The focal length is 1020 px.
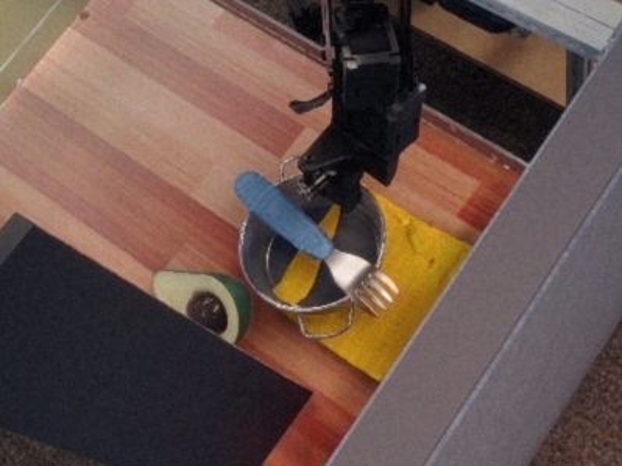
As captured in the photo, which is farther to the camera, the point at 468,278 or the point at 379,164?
the point at 379,164

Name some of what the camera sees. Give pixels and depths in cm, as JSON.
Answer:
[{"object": "silver metal pot", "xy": [257, 259], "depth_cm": 68.7}, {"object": "blue handled fork", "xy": [298, 228], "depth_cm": 66.0}]

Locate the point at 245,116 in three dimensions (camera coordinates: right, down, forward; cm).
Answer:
(-4.7, -8.5, 74.9)

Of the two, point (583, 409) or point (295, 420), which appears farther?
point (583, 409)

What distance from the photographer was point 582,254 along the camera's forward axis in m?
0.451

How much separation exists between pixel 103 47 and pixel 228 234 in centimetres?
19.4

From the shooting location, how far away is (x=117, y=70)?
0.789 metres

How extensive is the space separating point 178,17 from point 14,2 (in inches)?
9.69

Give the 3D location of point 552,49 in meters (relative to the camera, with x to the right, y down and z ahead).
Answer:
(0.264, -0.201, 1.106)

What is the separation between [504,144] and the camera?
126.5 centimetres

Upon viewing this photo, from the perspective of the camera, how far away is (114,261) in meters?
0.731

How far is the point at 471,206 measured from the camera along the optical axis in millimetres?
683

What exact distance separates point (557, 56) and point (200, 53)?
18.94 inches

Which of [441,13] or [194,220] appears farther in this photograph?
[441,13]

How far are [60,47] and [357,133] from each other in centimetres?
32.4

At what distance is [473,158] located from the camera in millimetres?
695

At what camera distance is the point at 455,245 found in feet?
2.185

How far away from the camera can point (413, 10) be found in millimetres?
1164
